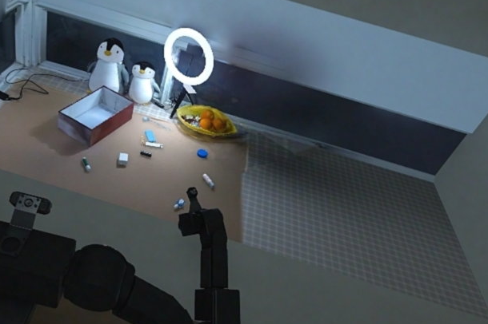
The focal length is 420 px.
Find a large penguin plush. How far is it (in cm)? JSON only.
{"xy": [112, 69], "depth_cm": 212.3}
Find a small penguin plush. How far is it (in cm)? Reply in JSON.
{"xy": [138, 94], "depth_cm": 217.4}
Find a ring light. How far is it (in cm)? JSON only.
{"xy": [181, 77], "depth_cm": 204.2}
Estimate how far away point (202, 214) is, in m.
1.19
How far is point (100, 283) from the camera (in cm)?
92.2
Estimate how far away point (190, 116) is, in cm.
218.6
